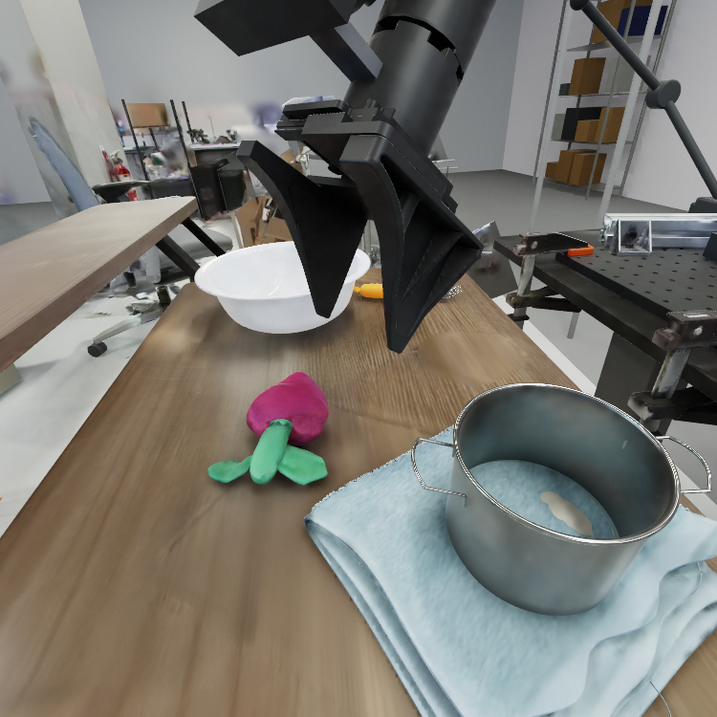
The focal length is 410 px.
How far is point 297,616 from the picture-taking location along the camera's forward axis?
0.215 meters

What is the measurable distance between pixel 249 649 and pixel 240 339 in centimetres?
33.9

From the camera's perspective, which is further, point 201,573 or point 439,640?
point 201,573

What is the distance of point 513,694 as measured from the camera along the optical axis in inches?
6.64

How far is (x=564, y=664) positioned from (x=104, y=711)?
0.204 m

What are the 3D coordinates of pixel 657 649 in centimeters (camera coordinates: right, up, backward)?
(13.8, -13.4, -18.6)

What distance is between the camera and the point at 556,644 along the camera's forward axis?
18.1cm

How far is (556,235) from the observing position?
0.546m

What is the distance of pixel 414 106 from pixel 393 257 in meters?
0.079

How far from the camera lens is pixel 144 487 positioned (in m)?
0.295

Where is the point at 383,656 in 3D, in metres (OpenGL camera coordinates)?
(0.012, -0.145, -0.197)

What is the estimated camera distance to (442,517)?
232 mm

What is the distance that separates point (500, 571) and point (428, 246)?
0.168 metres

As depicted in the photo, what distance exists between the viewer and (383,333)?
0.483 metres

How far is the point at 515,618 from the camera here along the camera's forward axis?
19.0 centimetres

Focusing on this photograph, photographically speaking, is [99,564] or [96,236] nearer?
[99,564]

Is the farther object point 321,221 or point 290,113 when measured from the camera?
point 321,221
